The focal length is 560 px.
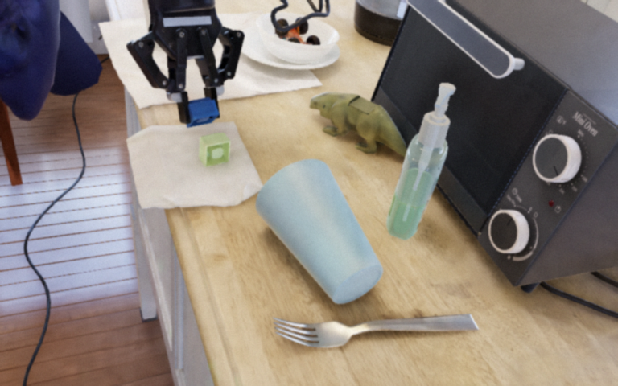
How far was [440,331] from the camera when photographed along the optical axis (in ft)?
1.726

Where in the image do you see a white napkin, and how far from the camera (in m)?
[152, 162], 0.655 m

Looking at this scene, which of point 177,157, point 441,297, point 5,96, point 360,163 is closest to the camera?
point 441,297

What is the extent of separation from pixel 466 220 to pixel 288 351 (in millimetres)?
263

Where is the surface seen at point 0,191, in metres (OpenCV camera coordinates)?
(-1.032, -0.004, 1.865)

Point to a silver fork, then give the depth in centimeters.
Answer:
[324,337], 49.9 centimeters

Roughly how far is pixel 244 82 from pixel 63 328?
1023 millimetres

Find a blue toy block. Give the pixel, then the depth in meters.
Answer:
[199, 116], 0.647 meters

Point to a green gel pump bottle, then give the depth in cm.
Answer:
[412,207], 58.9 cm

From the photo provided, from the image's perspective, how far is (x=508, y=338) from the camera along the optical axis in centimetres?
53.2

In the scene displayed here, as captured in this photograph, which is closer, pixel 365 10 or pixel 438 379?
pixel 438 379

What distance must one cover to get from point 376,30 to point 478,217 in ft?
1.722

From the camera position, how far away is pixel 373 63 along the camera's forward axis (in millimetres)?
962

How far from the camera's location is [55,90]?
2.223 meters

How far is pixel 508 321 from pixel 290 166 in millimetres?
264

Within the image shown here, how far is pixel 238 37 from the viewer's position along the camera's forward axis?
665mm

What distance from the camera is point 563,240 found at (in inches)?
20.80

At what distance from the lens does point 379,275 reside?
0.527m

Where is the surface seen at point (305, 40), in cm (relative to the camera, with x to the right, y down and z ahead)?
(-0.6, -26.3, 96.2)

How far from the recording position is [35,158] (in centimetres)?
202.3

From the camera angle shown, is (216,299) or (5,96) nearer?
(216,299)
